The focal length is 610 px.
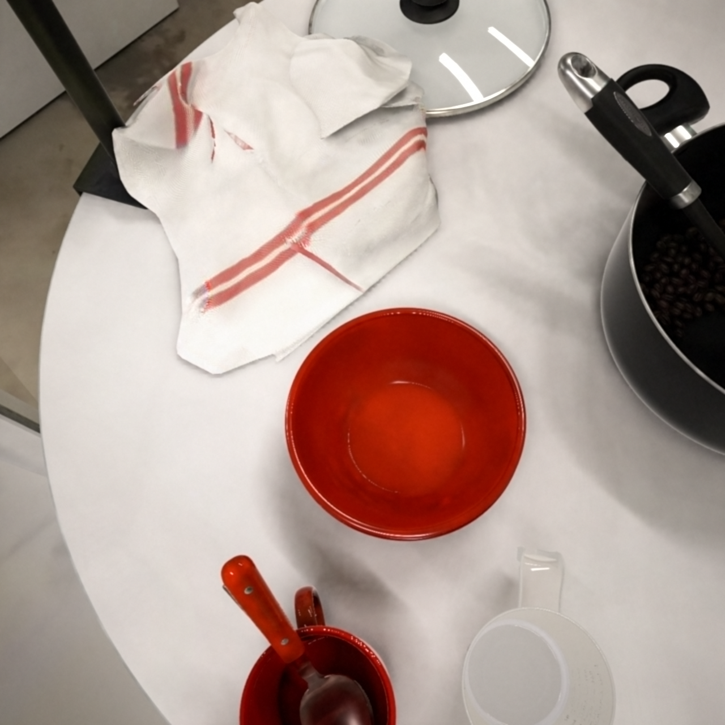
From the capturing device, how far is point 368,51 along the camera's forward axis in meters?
0.59

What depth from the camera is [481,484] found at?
0.42m

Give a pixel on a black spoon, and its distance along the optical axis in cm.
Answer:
(673, 184), 41.0 cm

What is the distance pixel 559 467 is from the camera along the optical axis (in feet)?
1.52

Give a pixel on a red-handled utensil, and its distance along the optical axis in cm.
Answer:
(341, 691), 39.0 cm

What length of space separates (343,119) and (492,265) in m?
0.18

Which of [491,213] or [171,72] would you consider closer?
[491,213]

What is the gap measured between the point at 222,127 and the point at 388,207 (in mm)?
177

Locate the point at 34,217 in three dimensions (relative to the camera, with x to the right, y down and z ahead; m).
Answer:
(-0.810, -0.358, 1.513)

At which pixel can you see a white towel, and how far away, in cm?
(279,119), 55.5 cm

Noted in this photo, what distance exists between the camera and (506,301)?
0.52 meters

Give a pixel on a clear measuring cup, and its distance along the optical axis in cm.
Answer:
(569, 682), 39.9 cm

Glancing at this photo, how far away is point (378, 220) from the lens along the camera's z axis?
535 millimetres

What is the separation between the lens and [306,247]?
0.53 meters

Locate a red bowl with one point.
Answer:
(415, 399)

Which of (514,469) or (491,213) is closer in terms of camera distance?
(514,469)

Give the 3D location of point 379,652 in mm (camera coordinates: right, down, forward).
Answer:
(12, 200, 424)

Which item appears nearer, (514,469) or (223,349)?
(514,469)

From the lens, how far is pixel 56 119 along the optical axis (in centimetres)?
163.3

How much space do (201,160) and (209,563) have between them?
359mm

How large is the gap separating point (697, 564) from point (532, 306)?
22.7 cm

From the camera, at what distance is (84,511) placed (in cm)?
47.7
